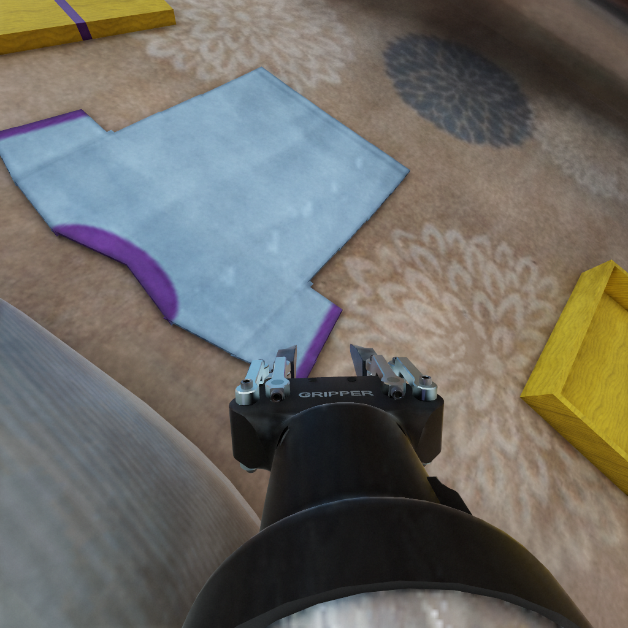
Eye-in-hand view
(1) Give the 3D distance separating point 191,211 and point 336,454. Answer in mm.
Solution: Approx. 363 mm.
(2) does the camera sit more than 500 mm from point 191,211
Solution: No.
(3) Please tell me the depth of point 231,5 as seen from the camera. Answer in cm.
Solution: Approx. 54.3 cm.
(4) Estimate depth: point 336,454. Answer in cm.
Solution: Approx. 6.8 cm.
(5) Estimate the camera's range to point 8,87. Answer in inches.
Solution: Approx. 14.4 in.
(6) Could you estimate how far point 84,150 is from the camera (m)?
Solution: Approx. 0.348 m.
